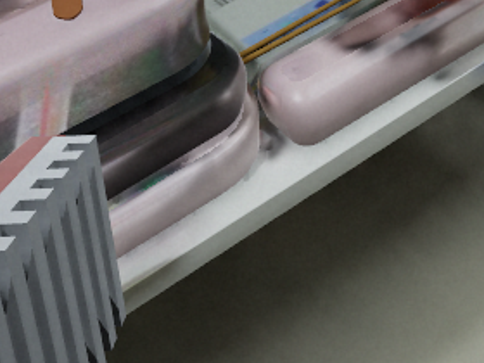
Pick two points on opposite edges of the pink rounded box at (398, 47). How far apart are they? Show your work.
Real span ≈ 9.4 cm
Endpoints: (376, 7), (418, 82)
Span in pixels = √((418 - 376)² + (82 - 7)²) = 86 px
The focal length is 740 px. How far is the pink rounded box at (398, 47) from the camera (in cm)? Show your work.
Depth = focal length · real span / span in pixels = 740 · 9.4 / 86 = 80.9 cm
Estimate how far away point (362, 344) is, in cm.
135.3
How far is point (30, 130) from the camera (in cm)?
56.5
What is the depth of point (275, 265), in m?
1.500
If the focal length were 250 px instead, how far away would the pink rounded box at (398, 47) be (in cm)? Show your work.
Depth = focal length · real span / span in pixels = 250 · 9.4 / 86 = 27.3 cm
